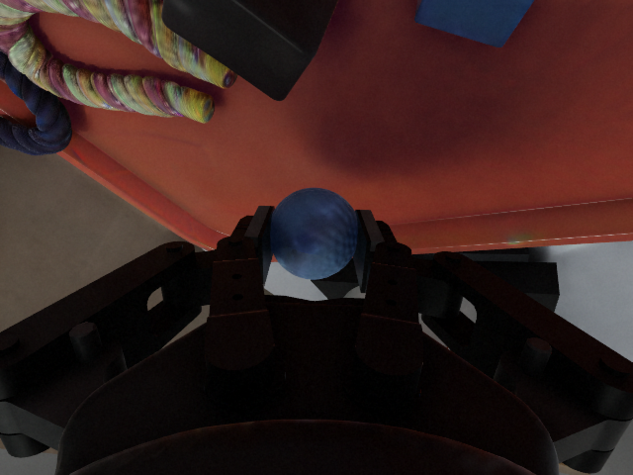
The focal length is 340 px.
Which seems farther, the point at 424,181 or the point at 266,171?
the point at 266,171

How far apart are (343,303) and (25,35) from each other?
196 mm

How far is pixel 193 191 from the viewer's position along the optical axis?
0.860 feet

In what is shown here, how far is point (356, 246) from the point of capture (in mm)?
146

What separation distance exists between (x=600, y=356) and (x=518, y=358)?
0.01 metres

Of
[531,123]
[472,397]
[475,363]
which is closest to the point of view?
[472,397]

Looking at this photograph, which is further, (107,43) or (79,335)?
(107,43)

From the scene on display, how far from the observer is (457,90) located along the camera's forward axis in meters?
0.14

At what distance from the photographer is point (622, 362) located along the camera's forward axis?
0.07m

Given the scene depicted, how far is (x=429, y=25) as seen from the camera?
0.11 meters

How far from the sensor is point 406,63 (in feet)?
0.44

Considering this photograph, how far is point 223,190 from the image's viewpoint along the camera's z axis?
0.821ft

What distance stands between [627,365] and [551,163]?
0.12 metres

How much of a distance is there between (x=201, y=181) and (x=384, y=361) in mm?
221

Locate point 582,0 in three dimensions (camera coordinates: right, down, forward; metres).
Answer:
(0.082, -0.073, 0.104)

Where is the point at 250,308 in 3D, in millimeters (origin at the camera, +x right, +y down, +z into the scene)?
(-14, 15, 73)

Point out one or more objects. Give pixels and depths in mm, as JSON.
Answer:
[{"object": "blue ball", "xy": [319, 235], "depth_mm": 132}]

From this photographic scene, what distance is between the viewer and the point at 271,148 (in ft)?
0.65
